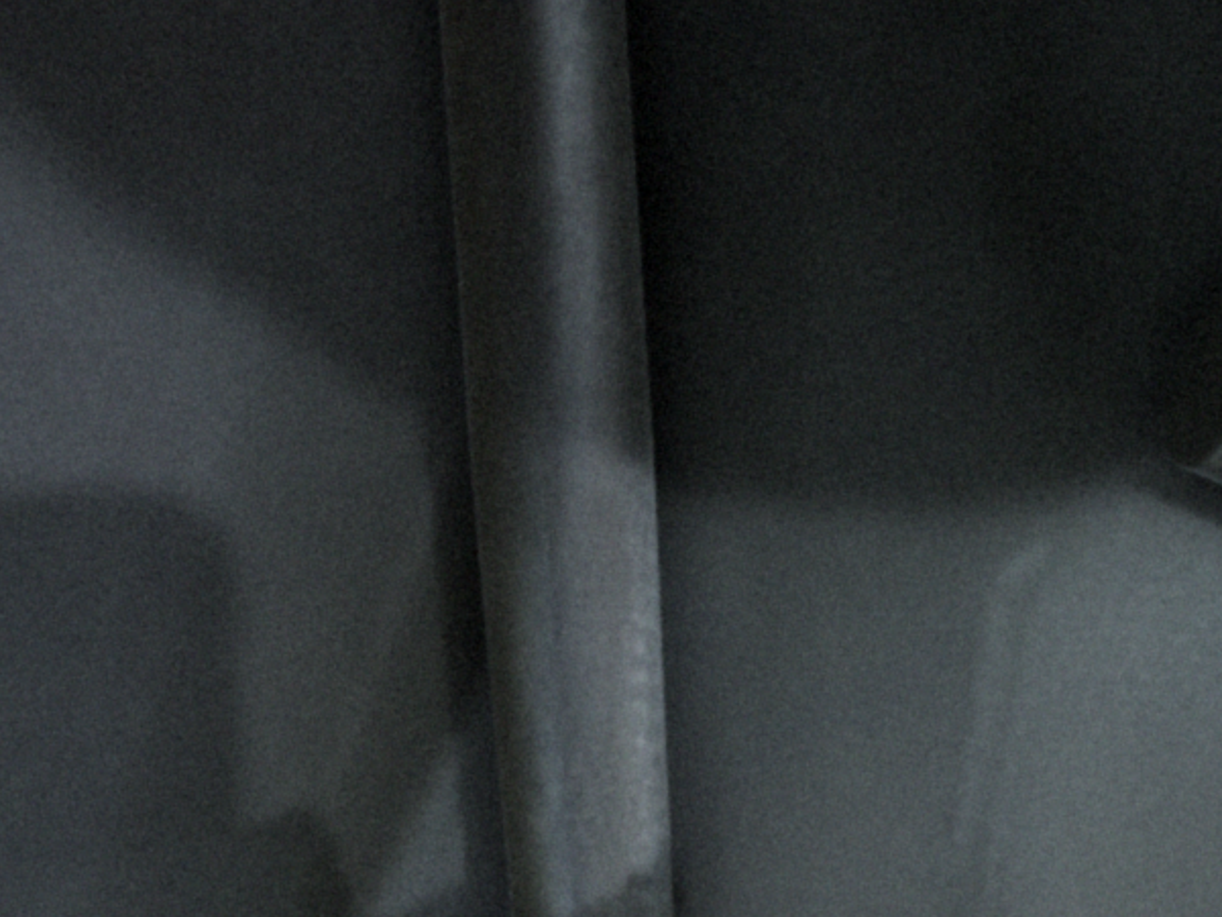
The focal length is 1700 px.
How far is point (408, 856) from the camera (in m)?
0.163
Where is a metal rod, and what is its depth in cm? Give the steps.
Pixel: (587, 325)
Edge pixels: (470, 446), (651, 434)
Apparent size = sqrt((651 - 470)^2 + (446 - 434)^2) = 181 px
Actual size ≈ 1.5 cm
Distance from the camera = focal length * actual size / apparent size = 1700 * 1.5 / 181 = 14.1 cm
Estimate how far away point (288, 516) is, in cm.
14.9
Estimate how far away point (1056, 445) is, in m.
0.153
